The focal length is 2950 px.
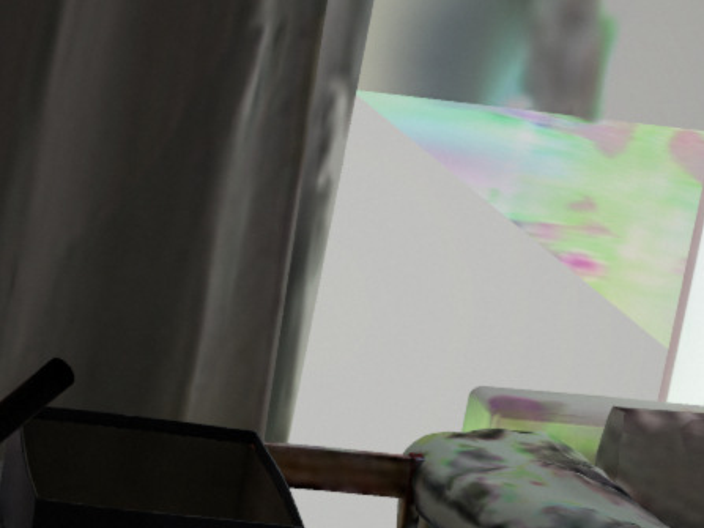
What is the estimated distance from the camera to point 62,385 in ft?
6.52

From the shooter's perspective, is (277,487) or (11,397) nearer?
(11,397)

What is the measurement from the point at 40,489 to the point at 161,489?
0.13 m

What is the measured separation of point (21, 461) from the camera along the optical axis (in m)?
2.99

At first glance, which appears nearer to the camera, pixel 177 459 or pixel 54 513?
pixel 54 513

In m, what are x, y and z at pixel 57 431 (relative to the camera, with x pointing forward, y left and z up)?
(3.156, 0.315, -0.179)

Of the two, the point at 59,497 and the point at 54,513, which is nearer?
the point at 54,513

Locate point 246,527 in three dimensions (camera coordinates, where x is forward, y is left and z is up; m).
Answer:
(2.903, 0.104, -0.259)

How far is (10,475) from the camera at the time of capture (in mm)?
3098

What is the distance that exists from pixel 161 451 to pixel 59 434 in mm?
113

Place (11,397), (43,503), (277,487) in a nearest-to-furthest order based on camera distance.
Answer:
1. (11,397)
2. (43,503)
3. (277,487)

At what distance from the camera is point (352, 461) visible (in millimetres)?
4019

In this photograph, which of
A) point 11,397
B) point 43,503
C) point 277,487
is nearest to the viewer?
point 11,397

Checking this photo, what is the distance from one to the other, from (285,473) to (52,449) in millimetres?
881

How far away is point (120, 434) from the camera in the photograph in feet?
10.40

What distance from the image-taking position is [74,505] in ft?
9.39

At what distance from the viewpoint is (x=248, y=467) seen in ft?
10.50

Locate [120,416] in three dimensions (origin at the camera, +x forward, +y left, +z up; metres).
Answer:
(3.168, 0.248, -0.164)

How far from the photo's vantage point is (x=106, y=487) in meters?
3.18

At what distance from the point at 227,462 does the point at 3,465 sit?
0.24 m

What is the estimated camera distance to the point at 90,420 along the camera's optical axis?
3.16 m

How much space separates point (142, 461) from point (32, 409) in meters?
1.22

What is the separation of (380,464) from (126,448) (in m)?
0.90
